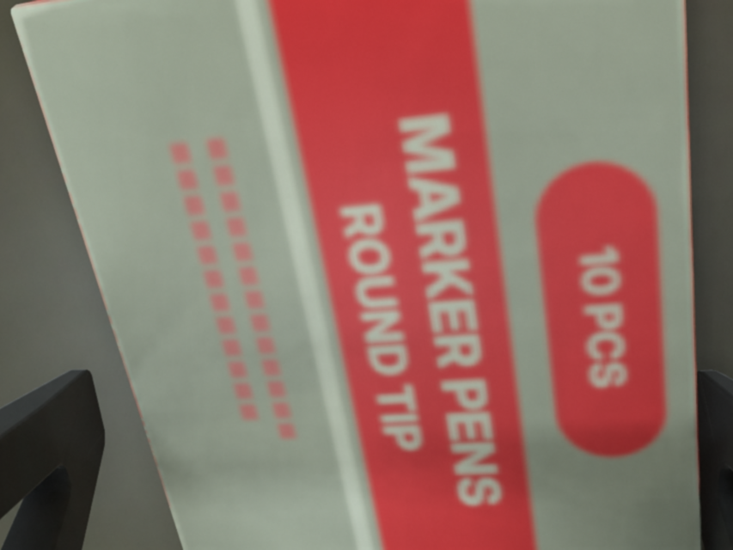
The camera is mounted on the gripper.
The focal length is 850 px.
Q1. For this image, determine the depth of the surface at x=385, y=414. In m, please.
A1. 0.119 m

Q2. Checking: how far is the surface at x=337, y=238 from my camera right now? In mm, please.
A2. 109 mm

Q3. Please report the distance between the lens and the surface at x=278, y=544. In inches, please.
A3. 5.2 in

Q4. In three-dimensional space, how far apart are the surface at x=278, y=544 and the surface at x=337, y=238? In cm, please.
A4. 5.3 cm

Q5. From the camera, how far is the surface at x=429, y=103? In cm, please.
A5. 10.0 cm

